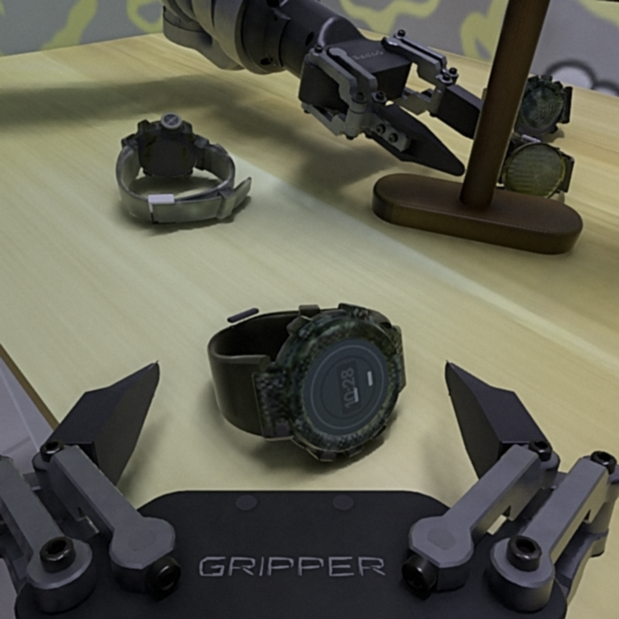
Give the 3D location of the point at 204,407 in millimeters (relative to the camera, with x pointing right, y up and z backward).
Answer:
(-42, -39, -207)

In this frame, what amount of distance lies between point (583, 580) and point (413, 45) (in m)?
0.324

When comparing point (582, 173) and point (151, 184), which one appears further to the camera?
point (582, 173)

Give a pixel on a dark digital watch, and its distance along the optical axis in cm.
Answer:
(342, 357), 17.7 cm

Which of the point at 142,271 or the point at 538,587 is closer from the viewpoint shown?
the point at 538,587

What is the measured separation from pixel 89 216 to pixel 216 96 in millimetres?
232

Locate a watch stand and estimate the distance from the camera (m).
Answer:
[405,206], 0.312 m

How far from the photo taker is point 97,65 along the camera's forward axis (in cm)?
54.9

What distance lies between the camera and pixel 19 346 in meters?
0.229

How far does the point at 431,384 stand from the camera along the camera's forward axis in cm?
22.2

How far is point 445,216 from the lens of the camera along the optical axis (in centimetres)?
30.7

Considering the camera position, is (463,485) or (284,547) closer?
(284,547)

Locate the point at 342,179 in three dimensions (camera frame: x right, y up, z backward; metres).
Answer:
(0.023, 0.091, -0.368)

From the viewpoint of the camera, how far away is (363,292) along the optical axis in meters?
0.268

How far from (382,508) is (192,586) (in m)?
0.039

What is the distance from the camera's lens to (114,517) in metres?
0.096

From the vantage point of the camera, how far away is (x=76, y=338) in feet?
0.767

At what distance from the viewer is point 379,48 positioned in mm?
352

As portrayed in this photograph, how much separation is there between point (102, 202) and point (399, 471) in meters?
0.248
